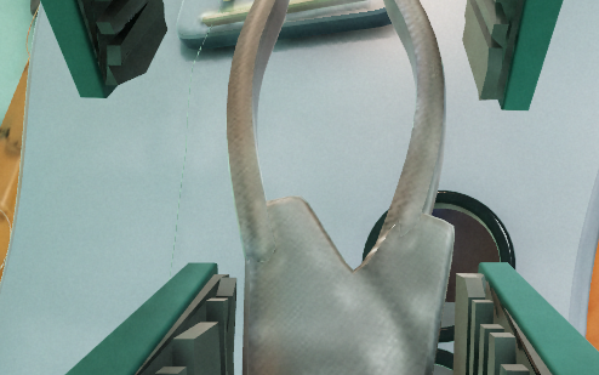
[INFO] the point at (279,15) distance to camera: 0.110m
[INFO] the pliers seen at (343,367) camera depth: 0.069m
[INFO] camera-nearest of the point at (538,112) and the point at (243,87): the point at (243,87)
